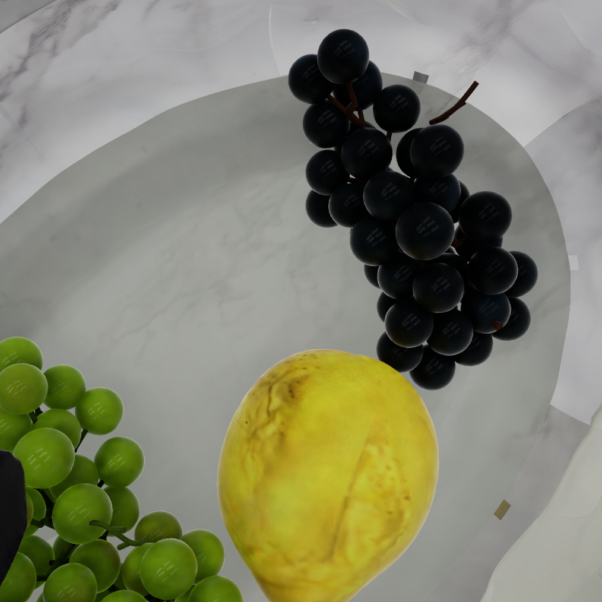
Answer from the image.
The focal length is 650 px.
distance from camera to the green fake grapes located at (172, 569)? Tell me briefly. 7.8 inches.
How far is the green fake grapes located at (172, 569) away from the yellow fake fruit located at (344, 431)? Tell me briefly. 2.7 inches
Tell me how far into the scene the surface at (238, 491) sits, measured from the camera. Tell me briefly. Roughly 8.0 inches.
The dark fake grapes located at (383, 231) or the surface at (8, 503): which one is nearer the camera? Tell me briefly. the surface at (8, 503)
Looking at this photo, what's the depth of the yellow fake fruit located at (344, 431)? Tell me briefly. Looks like 7.8 inches.
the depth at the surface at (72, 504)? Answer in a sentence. That's 8.1 inches.
